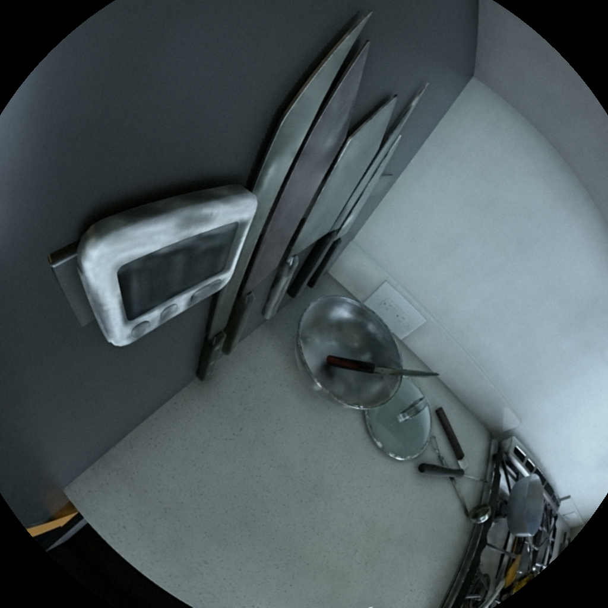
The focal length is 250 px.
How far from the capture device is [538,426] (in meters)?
0.408

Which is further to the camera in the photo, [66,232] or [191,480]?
[191,480]

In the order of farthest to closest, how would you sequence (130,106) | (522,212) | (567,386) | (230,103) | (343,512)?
(567,386)
(522,212)
(343,512)
(230,103)
(130,106)

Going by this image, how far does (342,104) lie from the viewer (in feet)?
0.322

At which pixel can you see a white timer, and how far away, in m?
(147,273), 0.074 m

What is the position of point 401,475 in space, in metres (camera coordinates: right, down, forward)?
(0.169, 0.298, 0.332)

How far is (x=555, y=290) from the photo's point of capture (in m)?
0.297

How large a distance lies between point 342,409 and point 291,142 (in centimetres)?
37.4

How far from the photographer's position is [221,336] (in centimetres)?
22.5

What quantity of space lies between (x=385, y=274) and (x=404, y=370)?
0.209 meters

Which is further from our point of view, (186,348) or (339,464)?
(339,464)

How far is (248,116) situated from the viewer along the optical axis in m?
0.075

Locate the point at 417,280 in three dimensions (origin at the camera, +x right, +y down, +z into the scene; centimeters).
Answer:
(23.5, -4.9, 47.5)

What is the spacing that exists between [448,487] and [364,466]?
0.769ft

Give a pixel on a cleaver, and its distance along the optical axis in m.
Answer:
[349,155], 0.156 m

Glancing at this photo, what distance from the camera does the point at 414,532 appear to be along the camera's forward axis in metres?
0.266

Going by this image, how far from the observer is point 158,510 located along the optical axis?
0.179 meters

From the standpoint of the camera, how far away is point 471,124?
268 millimetres

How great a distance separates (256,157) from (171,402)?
298 mm

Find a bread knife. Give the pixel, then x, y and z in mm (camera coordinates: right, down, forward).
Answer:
(285,144), at (-8, -73, 96)

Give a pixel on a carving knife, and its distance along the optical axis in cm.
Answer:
[324, 240], 28.6 cm
